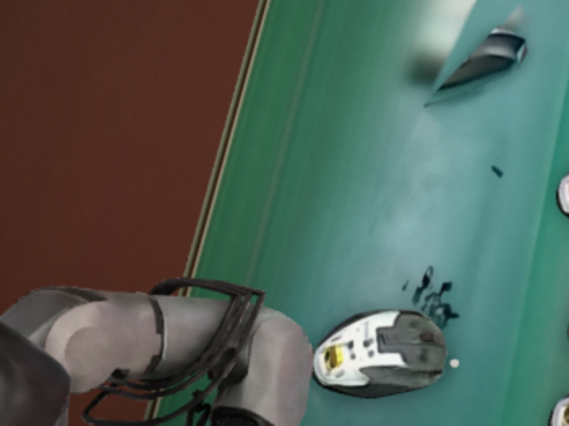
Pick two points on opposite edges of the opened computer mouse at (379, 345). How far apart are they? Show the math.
True span: about 7.6 cm
Opposite edges: (379, 309), (379, 396)
Span in pixels = 396 - 309 = 87 px
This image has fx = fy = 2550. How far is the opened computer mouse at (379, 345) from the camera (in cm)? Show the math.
Distance from the camera = focal length * true span / span in pixels = 2550 * 7.6 / 87 = 222.8 cm
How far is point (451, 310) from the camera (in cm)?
225.2
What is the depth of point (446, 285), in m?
2.265
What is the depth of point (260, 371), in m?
2.007
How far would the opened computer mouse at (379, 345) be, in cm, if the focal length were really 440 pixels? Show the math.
Distance from the camera = focal length * true span / span in pixels = 440 * 7.6 / 87 = 38.4 cm
